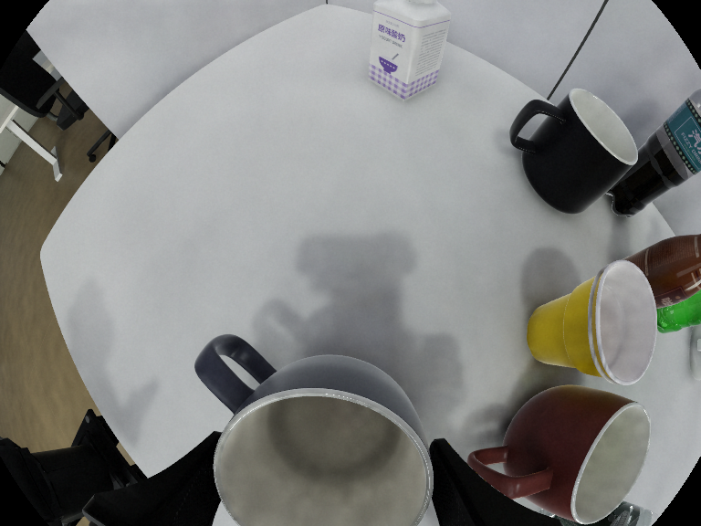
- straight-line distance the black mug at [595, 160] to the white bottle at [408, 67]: 17.9 cm
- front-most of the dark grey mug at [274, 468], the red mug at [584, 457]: The red mug
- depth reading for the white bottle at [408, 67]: 20.5 cm
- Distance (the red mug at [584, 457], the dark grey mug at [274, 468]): 17.0 cm
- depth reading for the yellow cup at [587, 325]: 10.6 cm
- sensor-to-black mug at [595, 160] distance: 14.0 cm
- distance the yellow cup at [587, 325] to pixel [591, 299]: 1.4 cm
